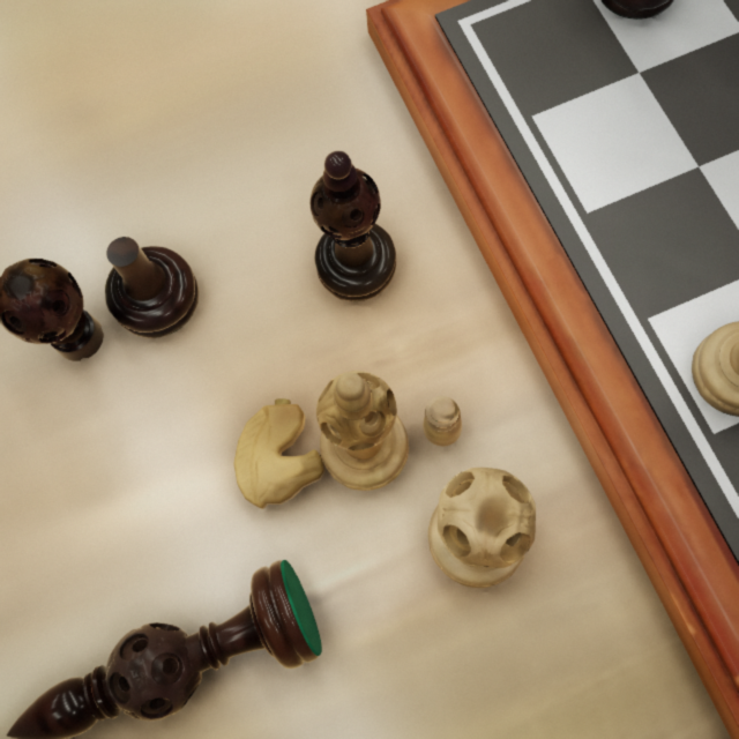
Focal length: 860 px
What's the camera's distance to the dark chessman located at [346, 244]? Measure in centimeters. Round it. Return JSON.
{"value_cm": 27}
What's the depth of the light pawn located at [374, 425] in this frame? Measure in centimeters. Round it. Return JSON.
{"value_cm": 23}
The light pawn located at [374, 425] from the spot at [583, 353], distance? Measure in centimeters. Round it. Return JSON.
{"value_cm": 8}
depth from camera for the spot at [694, 345]
Measure in centimeters. Round it. Return JSON.
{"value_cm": 26}
What is the depth value of the spot at [420, 345]? Measure in centimeters. Round it. Return JSON.
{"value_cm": 29}
Checking: how far is the spot at [164, 29] from my camera right now? Measure in centimeters. Round it. Return JSON.
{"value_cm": 33}
How far off is the spot at [420, 345] from the dark chessman located at [346, 244]? Measure in centimeters. Round it. Return JSON.
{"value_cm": 4}
